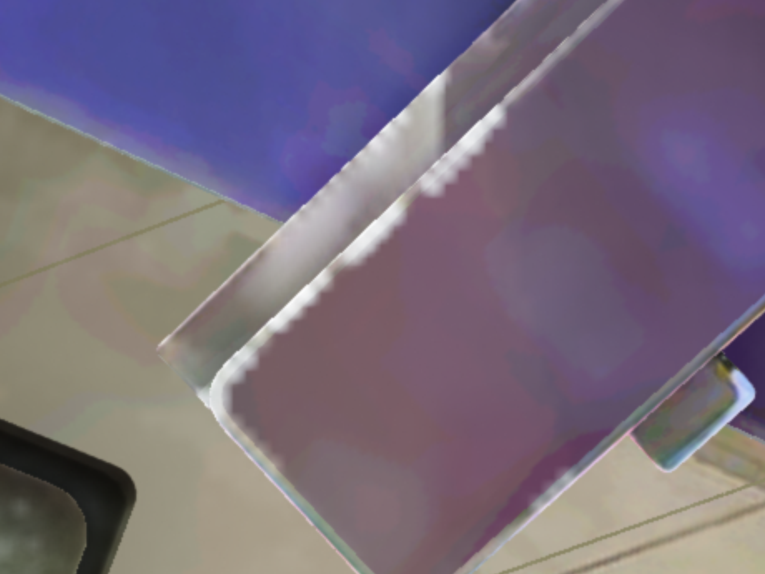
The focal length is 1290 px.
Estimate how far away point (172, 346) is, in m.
0.30
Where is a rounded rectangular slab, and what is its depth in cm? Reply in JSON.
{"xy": [446, 248], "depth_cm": 28.5}
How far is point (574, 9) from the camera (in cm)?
28.7
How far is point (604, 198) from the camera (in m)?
0.28
